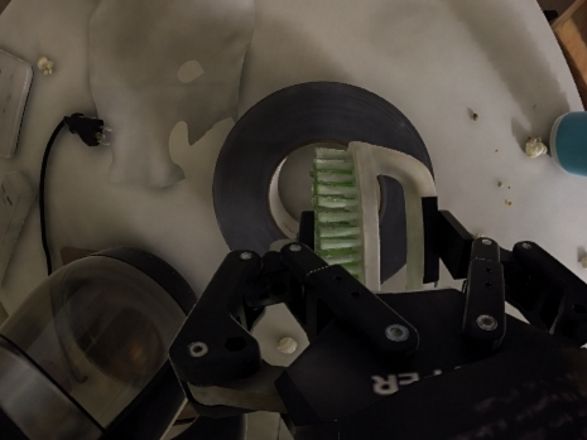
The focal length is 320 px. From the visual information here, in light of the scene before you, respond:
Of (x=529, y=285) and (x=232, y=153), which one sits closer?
(x=529, y=285)

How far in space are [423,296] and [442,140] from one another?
188 millimetres

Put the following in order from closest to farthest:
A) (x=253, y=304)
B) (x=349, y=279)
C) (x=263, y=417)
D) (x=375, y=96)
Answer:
(x=349, y=279), (x=253, y=304), (x=375, y=96), (x=263, y=417)

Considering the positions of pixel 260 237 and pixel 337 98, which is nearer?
pixel 337 98

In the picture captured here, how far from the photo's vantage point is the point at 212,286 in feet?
0.324

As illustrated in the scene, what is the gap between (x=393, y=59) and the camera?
0.222 metres

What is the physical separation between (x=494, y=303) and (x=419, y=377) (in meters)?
0.033

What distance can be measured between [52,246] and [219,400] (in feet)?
1.115

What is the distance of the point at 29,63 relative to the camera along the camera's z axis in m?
0.239

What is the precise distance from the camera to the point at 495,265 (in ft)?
0.303

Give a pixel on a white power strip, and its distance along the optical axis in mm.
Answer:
[13, 184], 248 mm

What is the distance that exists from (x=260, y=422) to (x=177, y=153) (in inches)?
10.86

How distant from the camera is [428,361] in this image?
69 millimetres

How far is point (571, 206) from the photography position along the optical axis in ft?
0.794

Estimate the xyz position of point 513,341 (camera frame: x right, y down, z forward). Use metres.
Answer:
(0.060, 0.036, 0.069)

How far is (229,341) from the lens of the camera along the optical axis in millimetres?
79

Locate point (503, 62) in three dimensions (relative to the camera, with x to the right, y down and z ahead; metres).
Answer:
(0.186, -0.138, 0.212)

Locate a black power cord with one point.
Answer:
(80, 124)

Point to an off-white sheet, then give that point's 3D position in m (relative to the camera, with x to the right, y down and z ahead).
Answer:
[139,46], at (-0.137, -0.145, 0.221)

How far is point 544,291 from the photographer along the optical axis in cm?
9.2
